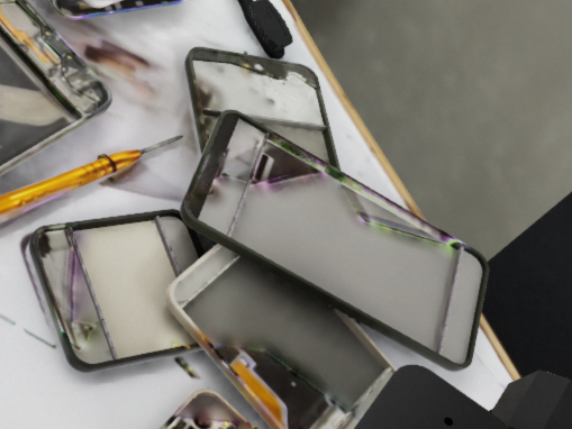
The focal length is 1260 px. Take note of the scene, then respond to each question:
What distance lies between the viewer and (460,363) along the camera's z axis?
0.583 metres

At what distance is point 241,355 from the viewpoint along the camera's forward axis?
54.1 centimetres

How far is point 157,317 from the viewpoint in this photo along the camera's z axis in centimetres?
54.0

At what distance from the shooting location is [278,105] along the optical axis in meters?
0.634

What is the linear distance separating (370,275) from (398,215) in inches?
1.71

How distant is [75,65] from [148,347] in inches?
5.40

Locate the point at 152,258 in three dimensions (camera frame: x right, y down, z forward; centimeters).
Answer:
(-5.9, 2.0, 55.4)

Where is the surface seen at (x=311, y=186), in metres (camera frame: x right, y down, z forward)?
(0.012, -0.013, 0.596)

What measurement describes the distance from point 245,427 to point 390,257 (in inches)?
4.62

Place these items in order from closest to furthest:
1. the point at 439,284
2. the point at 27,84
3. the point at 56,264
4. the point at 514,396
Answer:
the point at 514,396
the point at 56,264
the point at 27,84
the point at 439,284

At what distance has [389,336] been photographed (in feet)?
1.878

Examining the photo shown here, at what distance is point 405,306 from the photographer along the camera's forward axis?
1.924ft

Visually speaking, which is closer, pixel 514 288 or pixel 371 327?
pixel 371 327

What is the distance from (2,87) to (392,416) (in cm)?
24.7

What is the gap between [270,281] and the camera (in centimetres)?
56.7

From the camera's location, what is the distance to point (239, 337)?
1.791ft

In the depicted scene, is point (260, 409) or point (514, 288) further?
point (514, 288)
